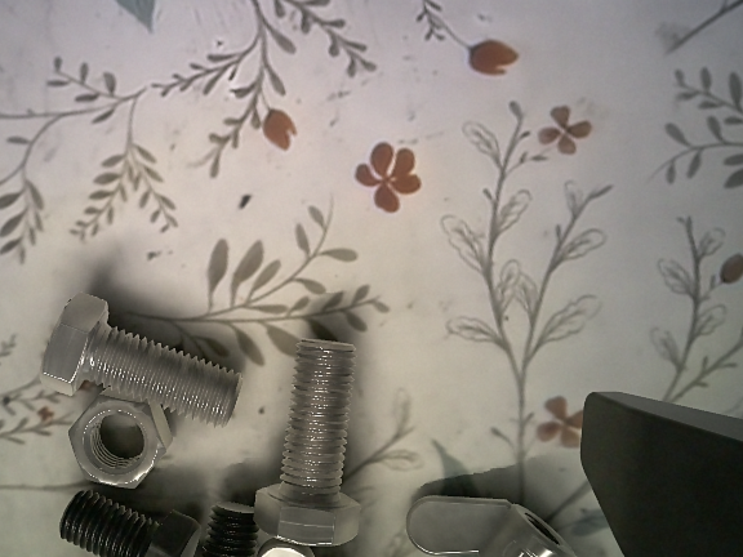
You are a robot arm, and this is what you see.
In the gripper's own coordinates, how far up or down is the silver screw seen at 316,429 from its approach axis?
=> down by 3.4 centimetres
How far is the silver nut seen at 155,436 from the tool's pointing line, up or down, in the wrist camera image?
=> down by 3.9 centimetres
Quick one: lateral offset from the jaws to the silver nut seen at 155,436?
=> left by 2.8 centimetres
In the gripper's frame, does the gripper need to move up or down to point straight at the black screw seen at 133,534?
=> down
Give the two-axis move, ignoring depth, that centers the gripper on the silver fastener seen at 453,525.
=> right by 4.8 centimetres, down by 6.2 centimetres
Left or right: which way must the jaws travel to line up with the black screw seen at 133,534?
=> left
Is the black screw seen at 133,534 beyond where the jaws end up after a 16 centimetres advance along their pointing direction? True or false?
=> false
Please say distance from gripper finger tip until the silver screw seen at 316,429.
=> about 9.0 centimetres
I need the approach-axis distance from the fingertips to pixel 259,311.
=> about 10.6 centimetres
